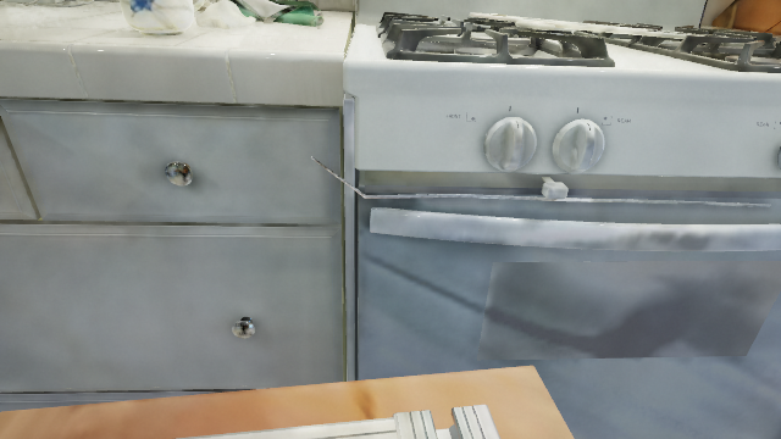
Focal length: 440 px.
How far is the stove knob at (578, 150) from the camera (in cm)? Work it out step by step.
True size ≈ 5.5 cm
Opposite edges: (578, 119), (578, 172)
Size in the image = 172 - 119 = 53 px
Distance = focal length * true size / size in the image = 440 * 5.5 / 53 = 45.7 cm
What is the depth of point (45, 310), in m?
0.612
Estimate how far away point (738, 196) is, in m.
0.515
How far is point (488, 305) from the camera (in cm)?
57.0
